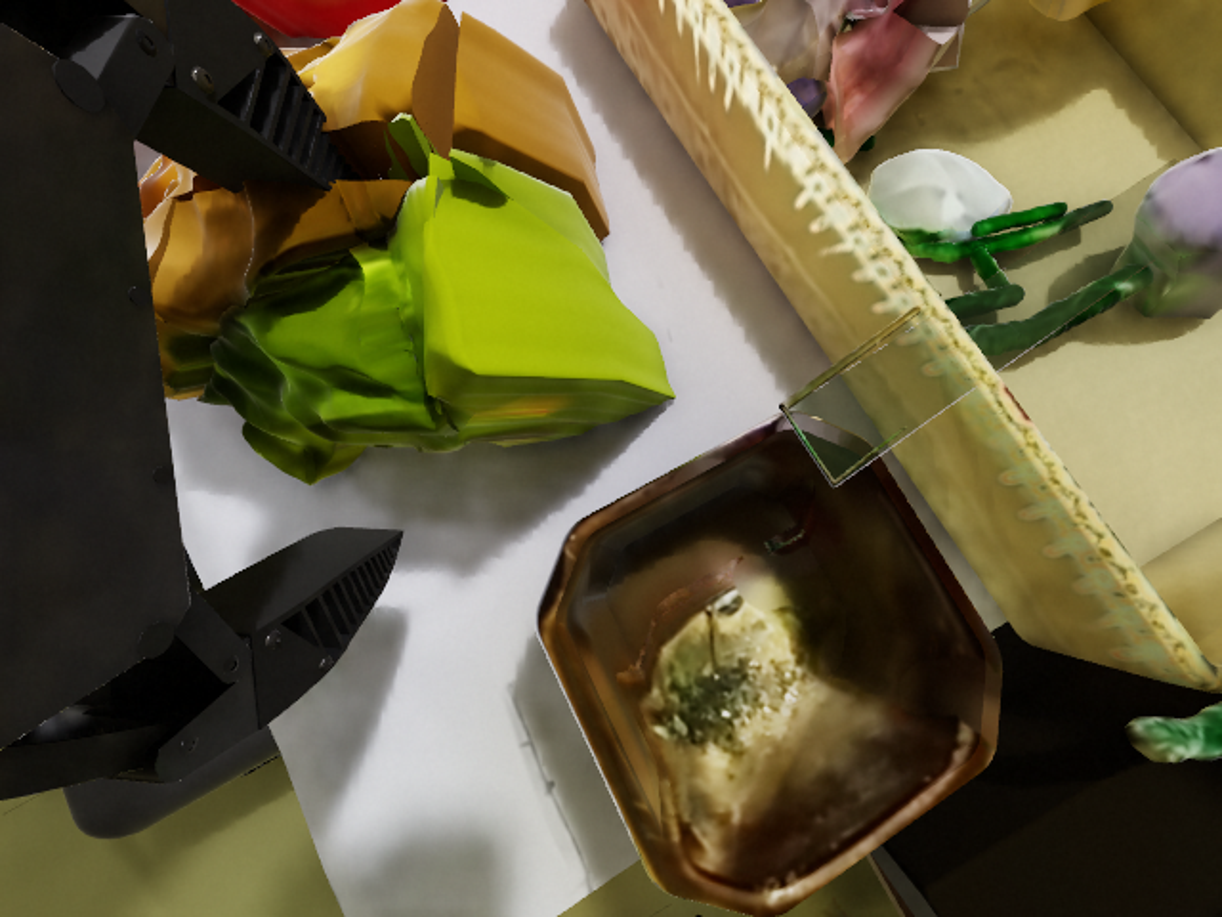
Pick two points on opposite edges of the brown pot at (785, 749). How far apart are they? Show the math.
Physical size ~ 12.1 cm
Edges: (668, 472), (872, 851)
Size in pixels = sqrt((872 - 668)**2 + (851 - 472)**2) = 430 px
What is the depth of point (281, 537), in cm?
21.3
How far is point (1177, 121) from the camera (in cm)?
22.7
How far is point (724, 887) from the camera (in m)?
0.13
